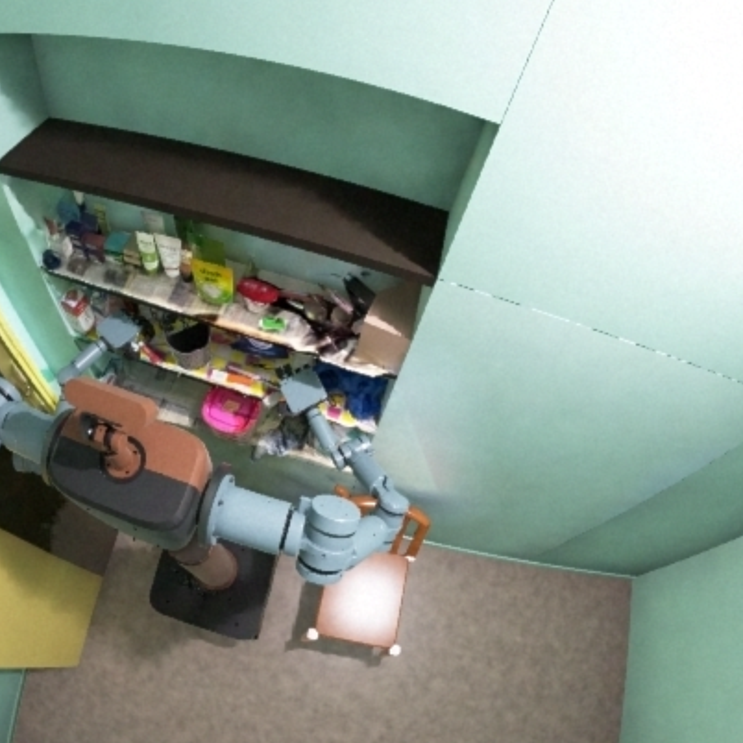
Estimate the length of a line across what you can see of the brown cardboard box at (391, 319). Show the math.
Physical size ≈ 20.2 cm
Endpoints: (376, 365), (403, 285)
Size in the image = √((403 - 376)² + (365 - 285)²) = 84 px
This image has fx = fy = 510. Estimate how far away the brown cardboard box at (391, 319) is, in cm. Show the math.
Depth = focal length · physical size / size in the image = 510 · 20.2 / 84 = 122.6 cm
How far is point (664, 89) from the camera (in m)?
0.571
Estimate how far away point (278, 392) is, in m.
1.443
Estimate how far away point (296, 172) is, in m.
1.004
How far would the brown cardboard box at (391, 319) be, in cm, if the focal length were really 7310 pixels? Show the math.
Depth = focal length · physical size / size in the image = 7310 · 20.2 / 84 = 1757.9 cm
